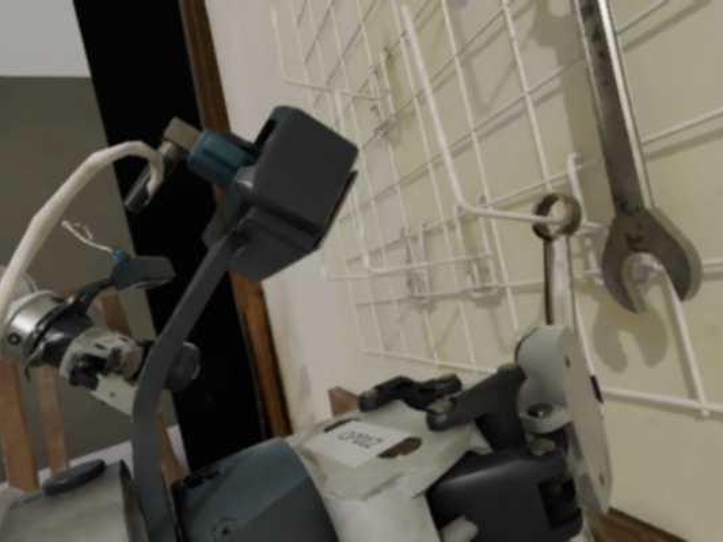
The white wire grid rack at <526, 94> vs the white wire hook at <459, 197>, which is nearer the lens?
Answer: the white wire hook
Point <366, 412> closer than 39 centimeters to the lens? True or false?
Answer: true
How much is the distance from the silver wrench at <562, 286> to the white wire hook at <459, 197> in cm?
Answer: 5.8 centimeters
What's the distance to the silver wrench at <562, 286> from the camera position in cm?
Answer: 18.2 centimeters
